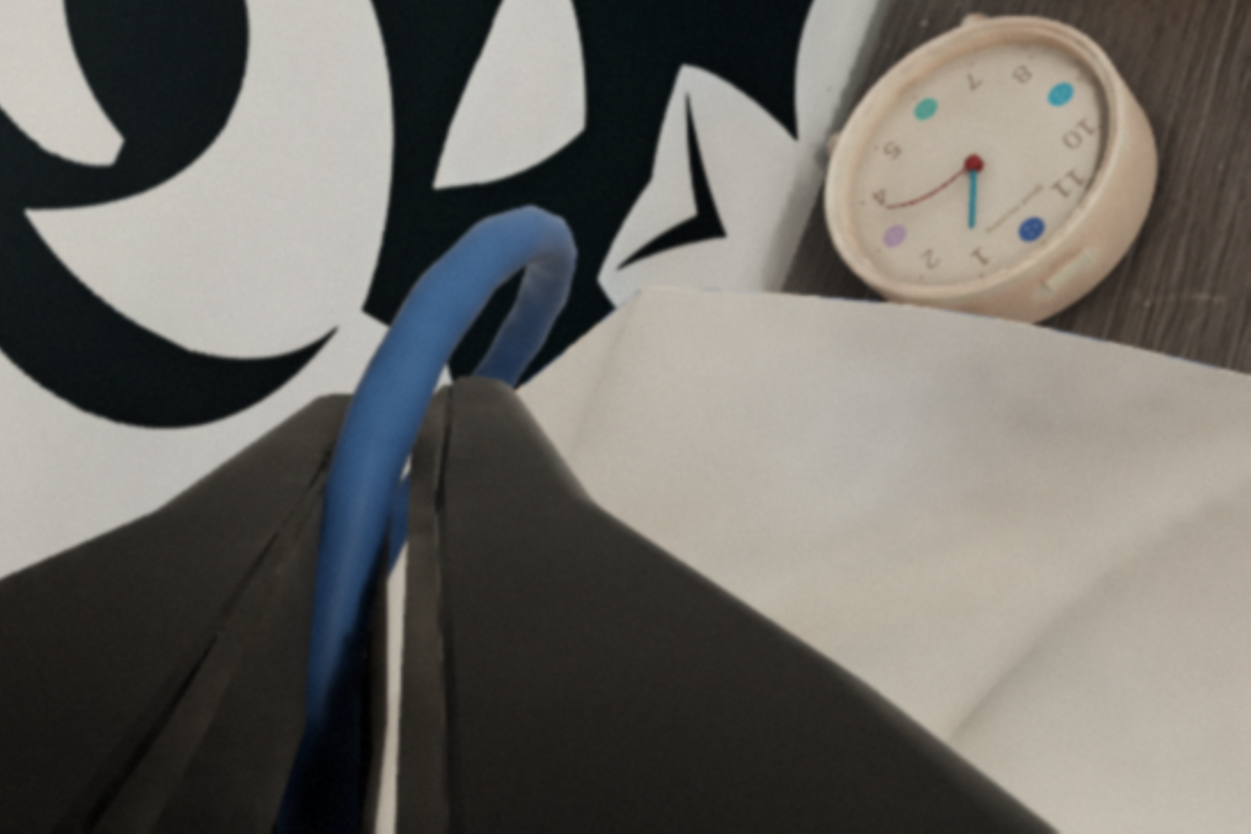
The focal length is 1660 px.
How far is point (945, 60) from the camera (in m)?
0.68
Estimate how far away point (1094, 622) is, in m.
0.40
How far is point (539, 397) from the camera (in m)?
0.25
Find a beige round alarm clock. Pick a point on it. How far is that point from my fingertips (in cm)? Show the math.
Where the fingertips would meet: at (409, 470), depth ≈ 11.7 cm
Beige round alarm clock: at (956, 140), depth ≈ 66.1 cm
Ahead = object depth - fingertip depth = 66.1 - 11.7 = 54.4 cm
Right of the fingertips ≈ 18.3 cm
Down from the fingertips ≈ -10.0 cm
Straight-line distance = √(ahead² + right² + down²) = √(54.4² + 18.3² + (-10.0)²) = 58.3 cm
